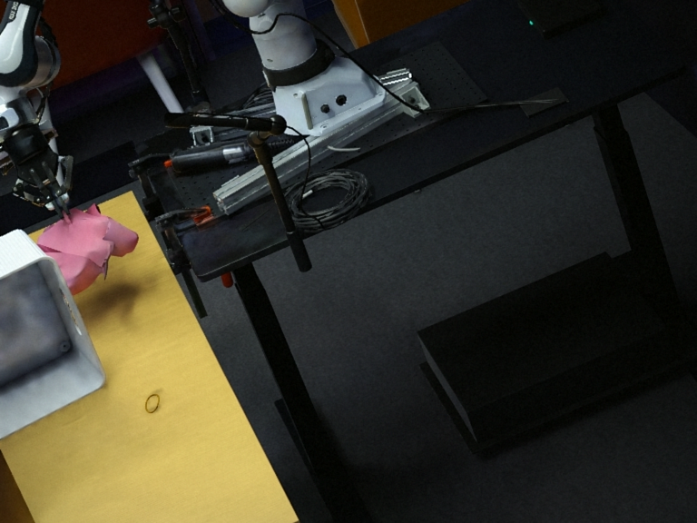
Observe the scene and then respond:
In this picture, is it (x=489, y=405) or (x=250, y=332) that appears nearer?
(x=489, y=405)

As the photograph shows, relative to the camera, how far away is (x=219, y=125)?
4398mm

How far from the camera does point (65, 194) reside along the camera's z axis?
467.4cm

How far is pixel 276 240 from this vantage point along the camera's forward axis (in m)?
4.737

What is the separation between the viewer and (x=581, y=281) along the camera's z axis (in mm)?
5463

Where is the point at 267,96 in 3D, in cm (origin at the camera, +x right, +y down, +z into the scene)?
(-16.6, -33.6, 519.6)

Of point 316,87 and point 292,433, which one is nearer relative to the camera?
point 316,87

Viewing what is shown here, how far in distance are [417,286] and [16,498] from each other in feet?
6.074

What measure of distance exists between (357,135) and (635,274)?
94.2 cm

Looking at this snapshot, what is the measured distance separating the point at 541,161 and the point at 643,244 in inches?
36.93

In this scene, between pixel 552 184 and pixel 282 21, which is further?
pixel 552 184

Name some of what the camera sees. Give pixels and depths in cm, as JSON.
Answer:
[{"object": "black cylinder", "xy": [183, 157], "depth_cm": 500.4}]

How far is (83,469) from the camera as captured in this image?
434.4 cm

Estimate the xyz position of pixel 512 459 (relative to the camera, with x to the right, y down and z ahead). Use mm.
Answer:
(337, 408, 5239)

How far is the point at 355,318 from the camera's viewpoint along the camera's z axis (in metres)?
5.856

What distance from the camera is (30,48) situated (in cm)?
456.5

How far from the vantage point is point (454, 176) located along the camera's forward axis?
6.246 metres

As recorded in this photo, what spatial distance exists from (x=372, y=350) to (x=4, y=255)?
1.440 m
